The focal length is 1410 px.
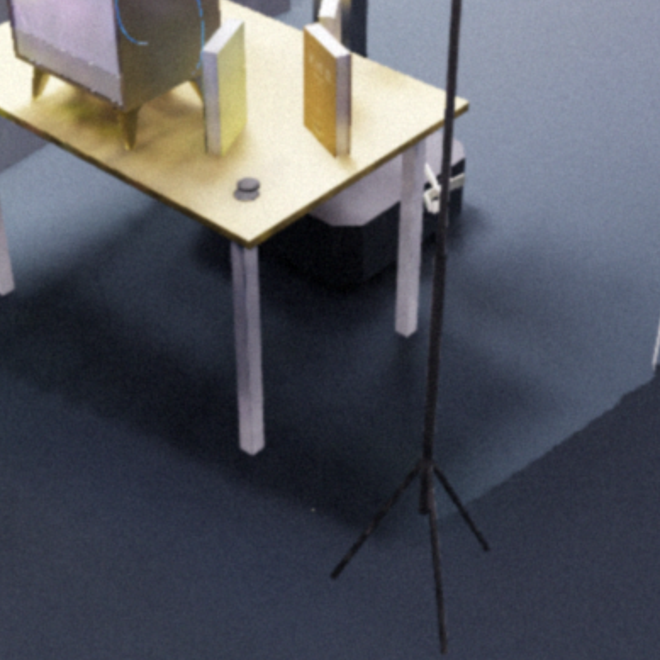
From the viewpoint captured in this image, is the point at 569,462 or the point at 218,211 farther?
the point at 569,462

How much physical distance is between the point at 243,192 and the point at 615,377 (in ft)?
4.112

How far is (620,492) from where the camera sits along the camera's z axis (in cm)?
352.6

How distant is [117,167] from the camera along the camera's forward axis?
3.292 meters

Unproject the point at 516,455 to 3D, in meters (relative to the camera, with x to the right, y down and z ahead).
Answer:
(0.478, 0.321, 3.627)

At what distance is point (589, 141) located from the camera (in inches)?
189.04

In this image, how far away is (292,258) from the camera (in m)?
4.193

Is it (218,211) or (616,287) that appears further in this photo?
(616,287)

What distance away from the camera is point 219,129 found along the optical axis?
3288mm

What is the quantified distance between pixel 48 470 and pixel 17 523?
0.600 feet

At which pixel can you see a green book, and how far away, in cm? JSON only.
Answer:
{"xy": [224, 43], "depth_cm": 320.3}

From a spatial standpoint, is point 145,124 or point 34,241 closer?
point 145,124

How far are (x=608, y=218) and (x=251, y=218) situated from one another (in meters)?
1.688

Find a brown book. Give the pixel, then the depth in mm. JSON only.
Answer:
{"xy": [330, 75], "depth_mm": 3211}

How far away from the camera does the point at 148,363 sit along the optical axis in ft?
12.789

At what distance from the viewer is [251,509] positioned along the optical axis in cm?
348.0

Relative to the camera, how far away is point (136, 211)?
4.466 metres

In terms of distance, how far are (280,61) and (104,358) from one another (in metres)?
0.951

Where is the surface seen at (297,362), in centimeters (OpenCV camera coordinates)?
(-8.9, 8.8, 390.6)
